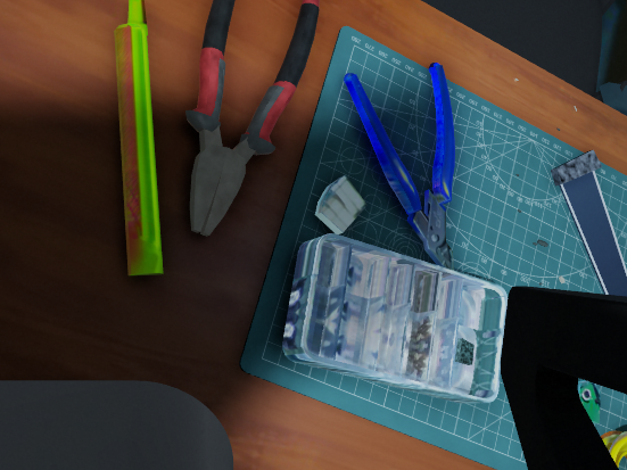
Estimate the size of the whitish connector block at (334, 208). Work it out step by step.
Real size ≈ 2.8 cm
Edge pixels: (322, 221), (355, 189)
Size in pixels = √((355 − 322)² + (221 − 189)²) = 46 px
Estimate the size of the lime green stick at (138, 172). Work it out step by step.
Real size ≈ 14.7 cm
Edge pixels: (128, 10), (145, 275)
Size in pixels = √((145 − 128)² + (275 − 10)²) = 266 px
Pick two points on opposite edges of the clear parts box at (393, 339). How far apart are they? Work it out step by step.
Real size ≈ 7.3 cm
Edge pixels: (382, 384), (414, 258)
Size in pixels = √((414 − 382)² + (384 − 258)²) = 130 px
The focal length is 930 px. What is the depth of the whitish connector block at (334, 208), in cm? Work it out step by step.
Depth = focal length × real size ÷ size in pixels = 930 × 2.8 ÷ 46 = 56.6 cm
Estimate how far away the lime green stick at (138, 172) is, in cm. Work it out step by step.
Depth = focal length × real size ÷ size in pixels = 930 × 14.7 ÷ 266 = 51.4 cm
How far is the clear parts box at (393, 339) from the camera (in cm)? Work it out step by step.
Depth = focal length × real size ÷ size in pixels = 930 × 7.3 ÷ 130 = 52.2 cm
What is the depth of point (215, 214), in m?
0.498
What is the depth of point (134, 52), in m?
0.498
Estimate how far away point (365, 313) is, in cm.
52.7
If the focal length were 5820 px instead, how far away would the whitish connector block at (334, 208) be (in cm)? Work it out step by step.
Depth = focal length × real size ÷ size in pixels = 5820 × 2.8 ÷ 46 = 354.3 cm
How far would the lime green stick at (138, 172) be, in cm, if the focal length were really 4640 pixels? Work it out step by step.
Depth = focal length × real size ÷ size in pixels = 4640 × 14.7 ÷ 266 = 256.4 cm
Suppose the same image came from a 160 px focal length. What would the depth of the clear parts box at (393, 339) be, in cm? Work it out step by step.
Depth = focal length × real size ÷ size in pixels = 160 × 7.3 ÷ 130 = 9.0 cm
